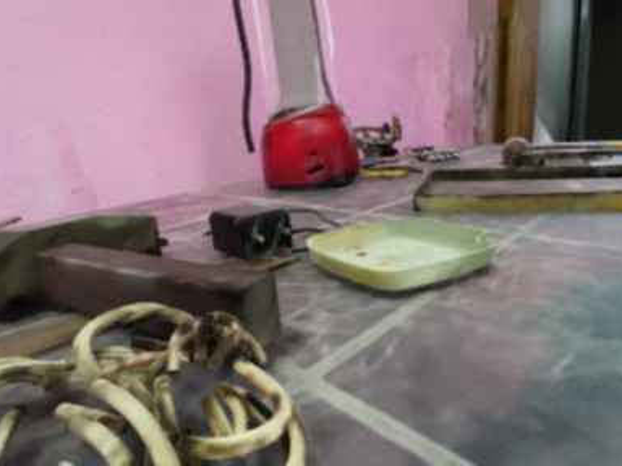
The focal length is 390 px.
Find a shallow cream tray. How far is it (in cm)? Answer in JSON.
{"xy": [368, 253], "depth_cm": 25.5}
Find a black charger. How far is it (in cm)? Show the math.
Position in the image: (250, 241)
Endpoints: (265, 207), (273, 252)
Size in the image = √((273 − 265)² + (252 − 207)²) = 46 px
True size ≈ 3.1 cm
Depth = focal length × true size ÷ size in the image = 390 × 3.1 ÷ 46 = 26.3 cm
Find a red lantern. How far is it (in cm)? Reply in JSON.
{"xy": [293, 120], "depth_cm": 50.5}
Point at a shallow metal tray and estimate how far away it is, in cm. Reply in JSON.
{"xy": [522, 191], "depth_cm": 39.8}
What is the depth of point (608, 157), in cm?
54.5
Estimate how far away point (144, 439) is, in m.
0.086
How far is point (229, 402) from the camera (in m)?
0.101
